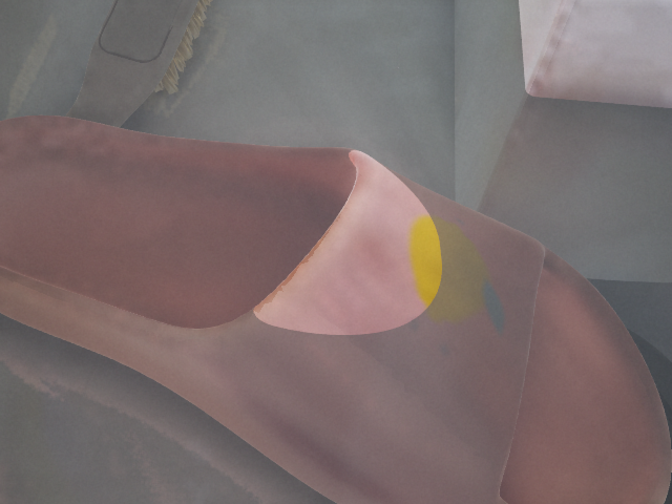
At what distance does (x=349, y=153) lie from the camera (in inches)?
9.53

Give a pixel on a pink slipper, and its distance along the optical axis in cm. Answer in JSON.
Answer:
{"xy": [357, 275], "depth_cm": 20.8}

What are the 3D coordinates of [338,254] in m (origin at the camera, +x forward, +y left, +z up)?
(0.206, -0.001, -0.001)

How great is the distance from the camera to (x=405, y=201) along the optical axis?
22.7 centimetres

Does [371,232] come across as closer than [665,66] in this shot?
Yes

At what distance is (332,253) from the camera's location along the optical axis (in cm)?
20.5

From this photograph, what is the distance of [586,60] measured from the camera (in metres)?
0.245

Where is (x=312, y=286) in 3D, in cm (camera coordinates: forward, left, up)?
(20.6, 0.6, -0.9)

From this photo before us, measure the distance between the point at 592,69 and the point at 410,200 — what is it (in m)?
0.073

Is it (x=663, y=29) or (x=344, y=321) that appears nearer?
(x=344, y=321)

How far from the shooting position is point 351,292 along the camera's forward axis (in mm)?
208

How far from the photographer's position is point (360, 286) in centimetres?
20.8

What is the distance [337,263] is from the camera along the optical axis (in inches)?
8.10

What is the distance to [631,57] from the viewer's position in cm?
24.3

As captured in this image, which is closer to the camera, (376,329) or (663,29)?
(376,329)

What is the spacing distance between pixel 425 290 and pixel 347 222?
0.029m

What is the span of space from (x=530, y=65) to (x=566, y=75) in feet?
0.040
